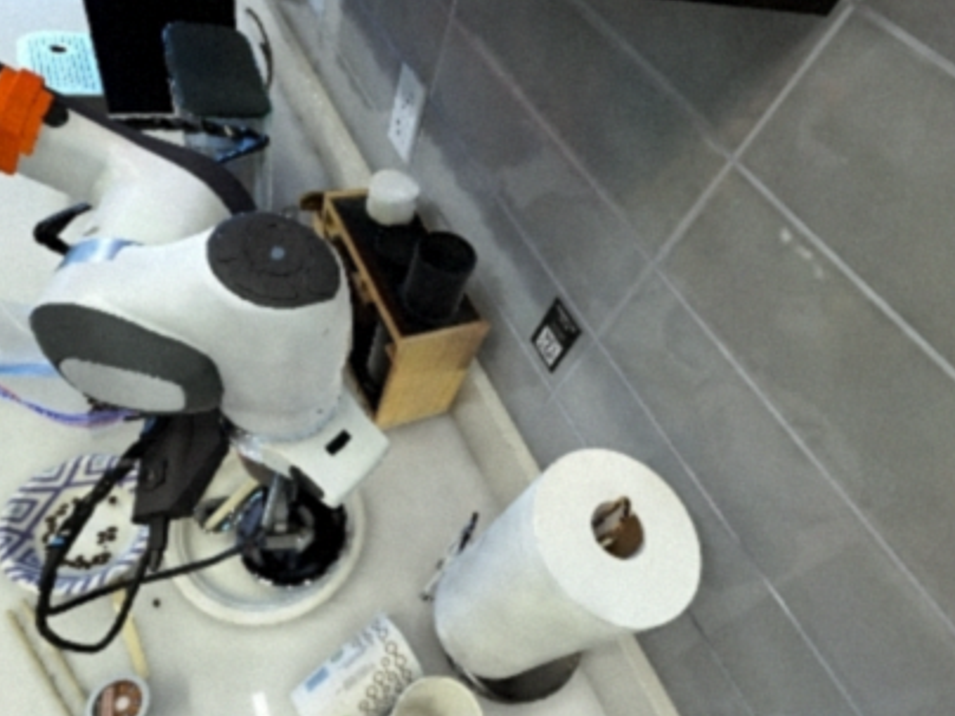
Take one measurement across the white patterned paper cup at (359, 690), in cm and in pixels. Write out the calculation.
Actual size: about 7.0 cm
Endpoints: (331, 657), (380, 713)
Size in the image = sqrt((380 - 331)^2 + (713 - 657)^2) = 74 px
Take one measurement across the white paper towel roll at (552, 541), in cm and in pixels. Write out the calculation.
Actual size: about 12.9 cm
Endpoints: (532, 483), (588, 647)
Size in the image = sqrt((588 - 532)^2 + (647 - 483)^2) = 173 px
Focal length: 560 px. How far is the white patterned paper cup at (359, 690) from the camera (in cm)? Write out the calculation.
Distance from the camera = focal length * actual size / size in the image = 560 * 7.0 / 74 = 53.0 cm
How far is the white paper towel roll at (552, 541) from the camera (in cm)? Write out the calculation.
Distance from the camera = focal length * actual size / size in the image = 560 * 12.9 / 173 = 41.8 cm
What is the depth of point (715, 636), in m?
0.50
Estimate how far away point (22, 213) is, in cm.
83.9
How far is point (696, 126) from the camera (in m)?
0.41
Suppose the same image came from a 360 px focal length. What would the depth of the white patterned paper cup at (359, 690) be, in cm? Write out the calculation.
Distance from the camera = focal length * actual size / size in the image = 360 * 7.0 / 74 = 34.1 cm
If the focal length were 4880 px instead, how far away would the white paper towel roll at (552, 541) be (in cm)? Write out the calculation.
Distance from the camera = focal length * actual size / size in the image = 4880 * 12.9 / 173 = 363.9 cm
